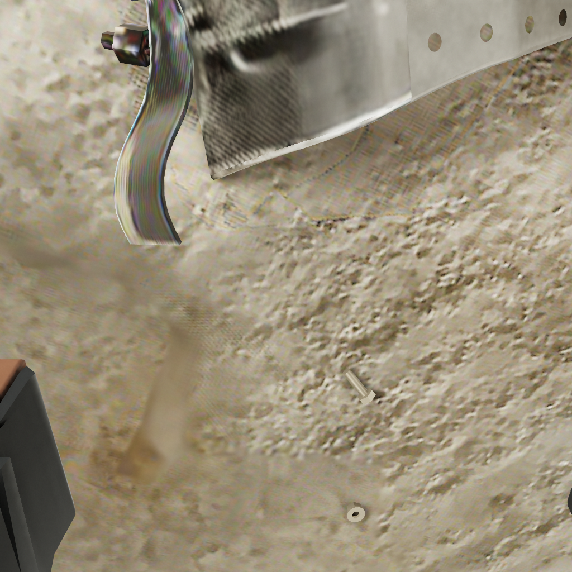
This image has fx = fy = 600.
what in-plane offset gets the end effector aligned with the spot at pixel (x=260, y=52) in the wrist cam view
Left 17 millimeters, up 15 millimeters.
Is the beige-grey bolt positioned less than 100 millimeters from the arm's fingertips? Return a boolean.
False
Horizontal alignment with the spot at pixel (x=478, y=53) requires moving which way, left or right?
Right.
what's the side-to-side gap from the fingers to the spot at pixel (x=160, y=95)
Left 55 millimeters.
